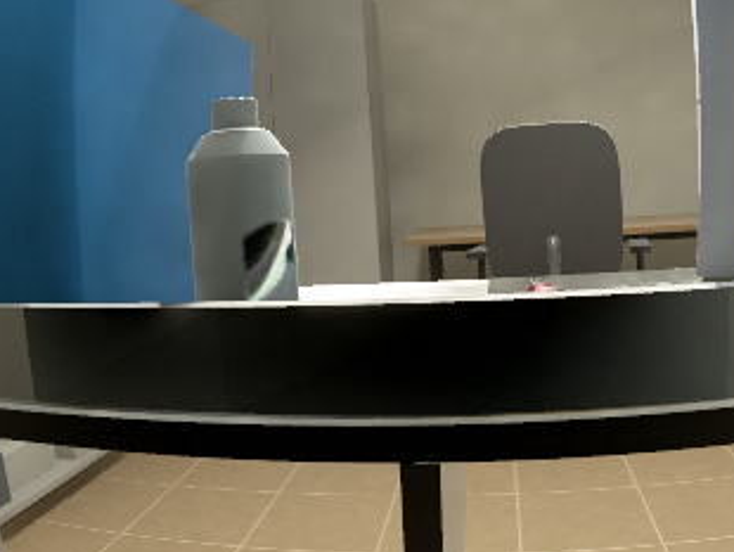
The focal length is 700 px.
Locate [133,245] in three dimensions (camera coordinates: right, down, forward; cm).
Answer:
(-16.0, -2.0, 46.3)

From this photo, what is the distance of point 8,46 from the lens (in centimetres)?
36.7

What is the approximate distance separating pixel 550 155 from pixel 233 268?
193.4 centimetres

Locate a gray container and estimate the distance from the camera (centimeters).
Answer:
[235,174], 37.4 centimeters

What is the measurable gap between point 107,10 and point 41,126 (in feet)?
0.308

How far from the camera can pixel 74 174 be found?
38.6 centimetres

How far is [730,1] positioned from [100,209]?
1.219 feet

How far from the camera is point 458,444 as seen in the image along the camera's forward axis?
29.7 cm

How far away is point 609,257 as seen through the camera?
2189 millimetres

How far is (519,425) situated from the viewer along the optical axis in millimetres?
291

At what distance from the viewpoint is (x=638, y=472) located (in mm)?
2068

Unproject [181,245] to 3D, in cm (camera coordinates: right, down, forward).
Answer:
(-14.7, -2.3, 54.0)

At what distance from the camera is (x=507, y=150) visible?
219.9 cm

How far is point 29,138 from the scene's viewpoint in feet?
1.228
